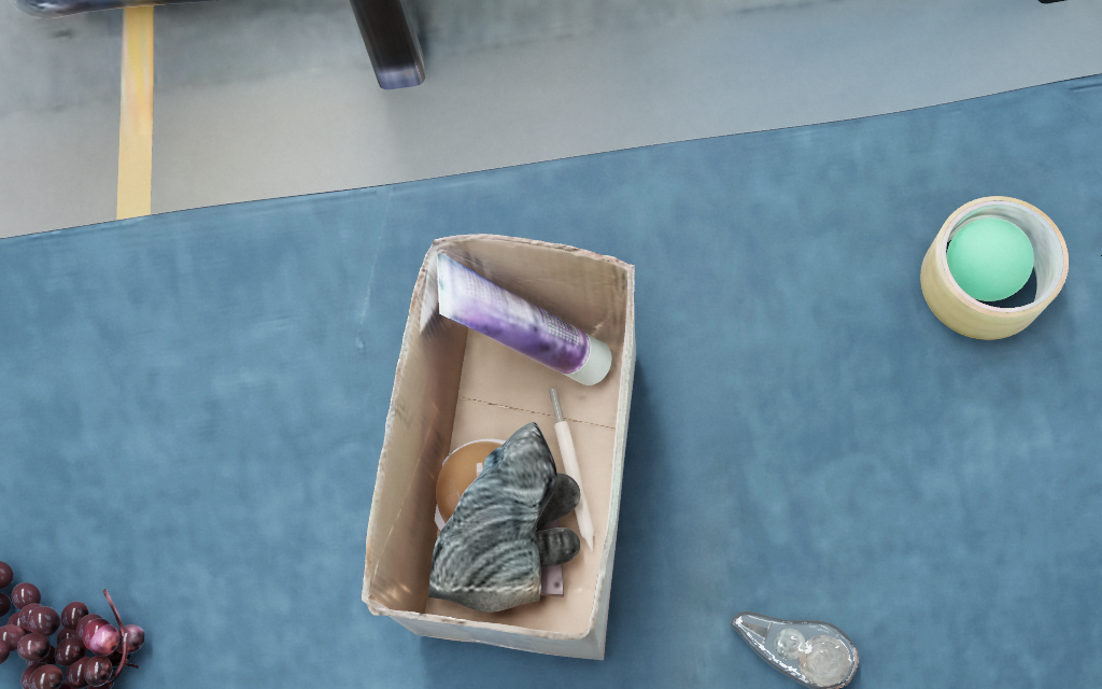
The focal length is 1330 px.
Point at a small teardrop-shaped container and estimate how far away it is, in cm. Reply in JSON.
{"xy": [790, 641], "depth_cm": 88.6}
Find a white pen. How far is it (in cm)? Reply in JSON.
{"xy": [560, 426], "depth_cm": 93.4}
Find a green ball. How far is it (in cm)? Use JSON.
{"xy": [999, 269], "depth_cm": 91.6}
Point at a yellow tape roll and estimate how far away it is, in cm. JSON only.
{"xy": [947, 309], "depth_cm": 93.8}
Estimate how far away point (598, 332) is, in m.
0.93
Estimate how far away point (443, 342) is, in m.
0.89
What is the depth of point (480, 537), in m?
0.86
